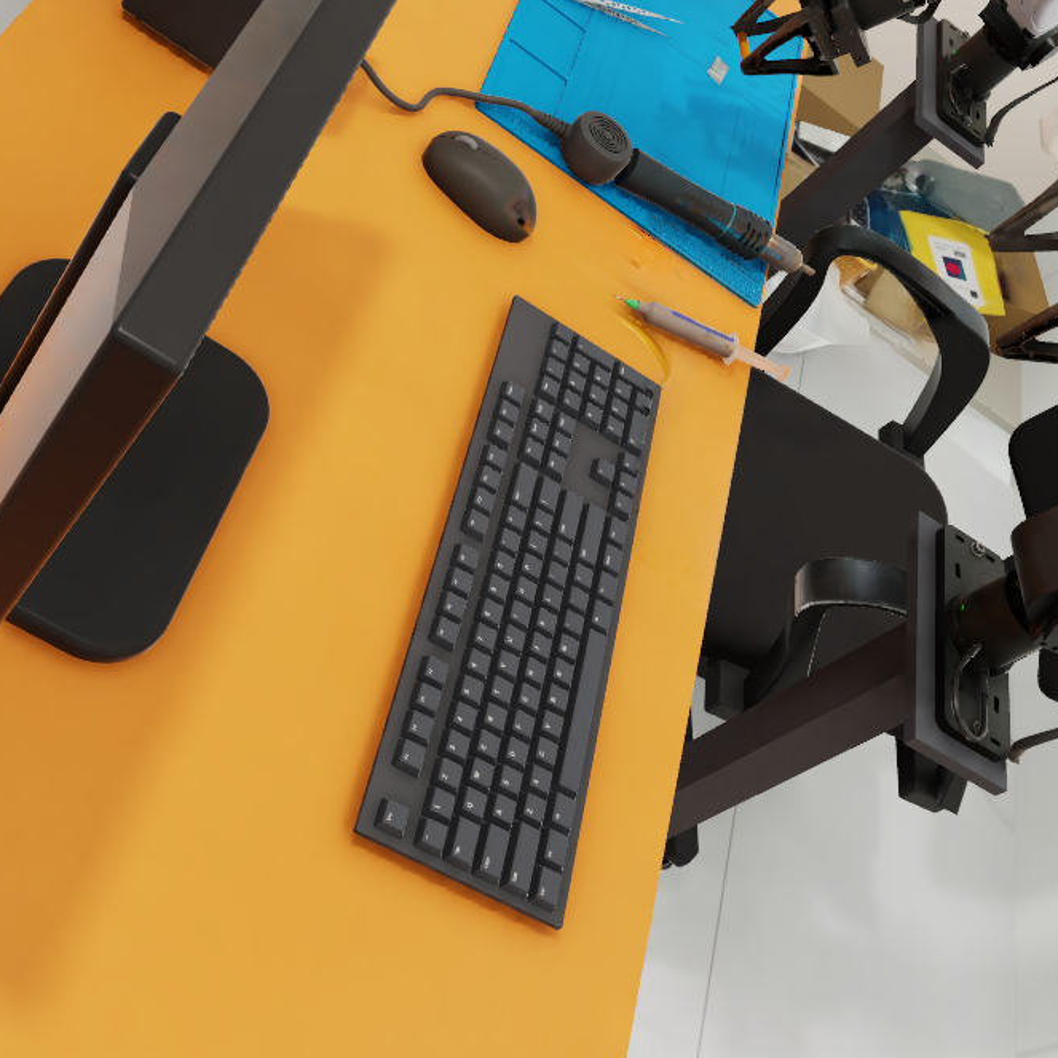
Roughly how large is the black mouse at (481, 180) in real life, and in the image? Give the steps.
True span ≈ 10.2 cm
Edge pixels: (434, 137), (534, 229)
Span in pixels = √((534 − 434)² + (229 − 137)²) = 136 px
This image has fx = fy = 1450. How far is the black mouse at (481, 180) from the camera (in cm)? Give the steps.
Depth = focal length × true span / span in pixels = 1450 × 10.2 / 136 = 108.7 cm
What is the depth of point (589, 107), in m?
1.263
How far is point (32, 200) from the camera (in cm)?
88.3
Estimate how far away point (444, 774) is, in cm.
81.6
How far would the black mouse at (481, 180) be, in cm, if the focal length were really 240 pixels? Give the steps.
Depth = focal length × true span / span in pixels = 240 × 10.2 / 136 = 18.0 cm
